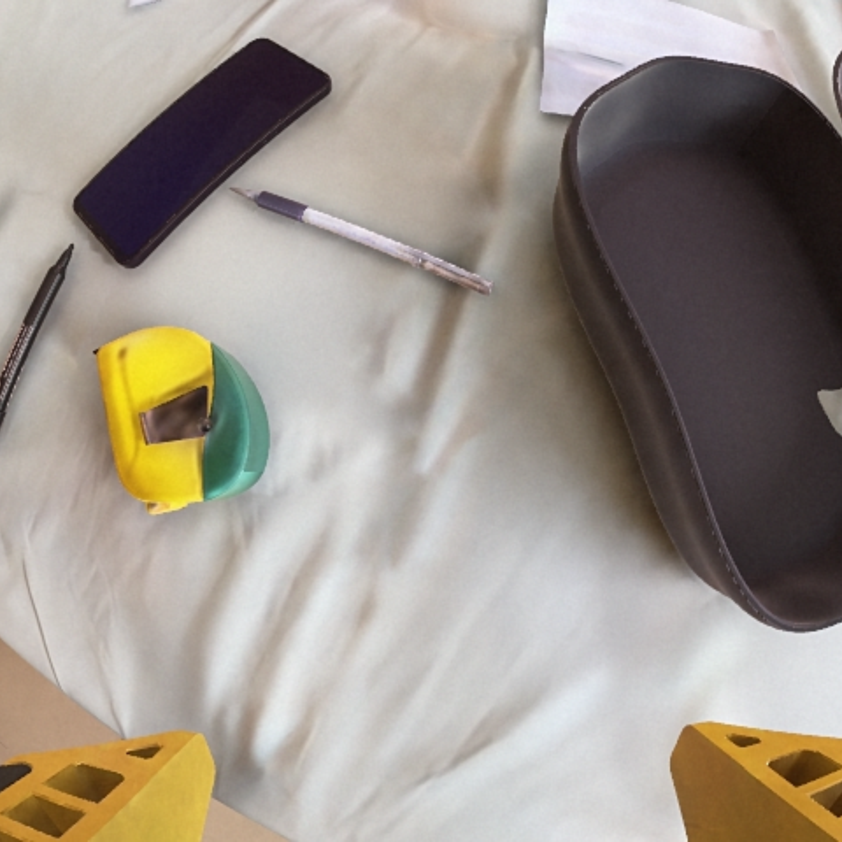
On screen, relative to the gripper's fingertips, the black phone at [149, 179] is higher.
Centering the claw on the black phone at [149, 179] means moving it 16.5 cm to the left and 15.1 cm up.
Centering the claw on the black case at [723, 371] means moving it 16.4 cm to the right and 4.2 cm up.
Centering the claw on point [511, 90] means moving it 5.3 cm to the right and 20.7 cm up.
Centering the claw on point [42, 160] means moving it 27.3 cm to the left and 18.8 cm up.
